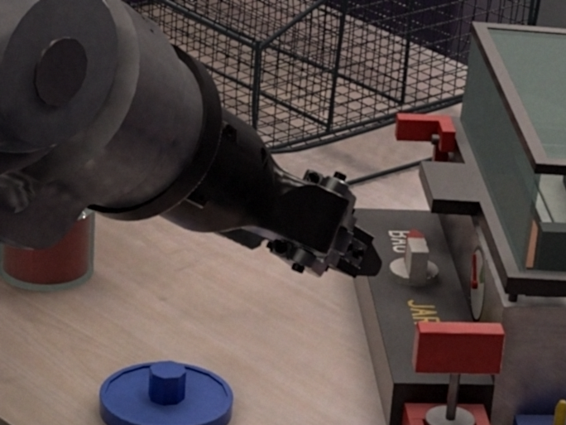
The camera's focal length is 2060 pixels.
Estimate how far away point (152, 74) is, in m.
0.710
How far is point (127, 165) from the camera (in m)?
0.714
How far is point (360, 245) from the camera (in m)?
0.891
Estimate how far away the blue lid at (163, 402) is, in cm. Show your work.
Real size ~ 6.9 cm
Endpoints: (99, 402), (233, 402)
Size in the image = 233 - 99 = 134 px
Depth = focal length * real size / size in the image = 2060 * 6.9 / 134 = 106.1 cm
